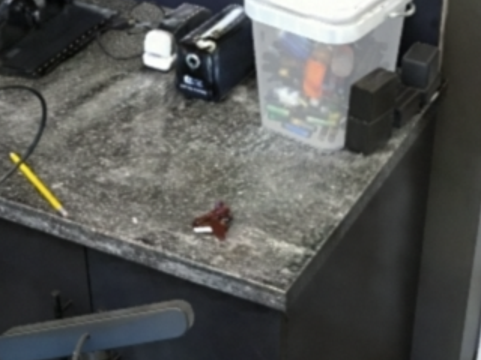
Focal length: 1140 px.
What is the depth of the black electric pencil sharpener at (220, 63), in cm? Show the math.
Real span: about 11.5 cm
Edges: (196, 29), (237, 86)
Span in the image = sqrt((237 - 196)^2 + (86 - 29)^2) = 70 px
Distance = focal length * real span / span in the image = 1140 * 11.5 / 70 = 187.3 cm
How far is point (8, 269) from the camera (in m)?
1.725
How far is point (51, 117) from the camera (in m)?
1.802
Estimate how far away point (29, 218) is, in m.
1.621
